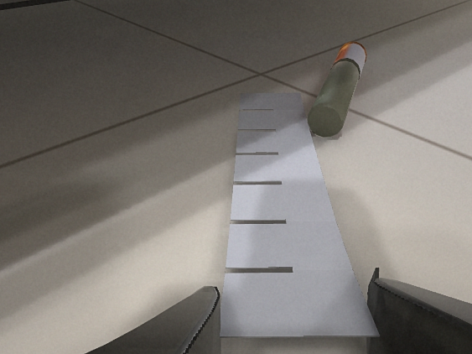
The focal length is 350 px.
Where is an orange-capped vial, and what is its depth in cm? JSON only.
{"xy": [325, 119], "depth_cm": 13.7}
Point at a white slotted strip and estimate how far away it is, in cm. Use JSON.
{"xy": [332, 293], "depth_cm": 7.3}
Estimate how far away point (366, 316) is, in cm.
6.7
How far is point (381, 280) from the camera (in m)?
0.066
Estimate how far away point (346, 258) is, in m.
0.083
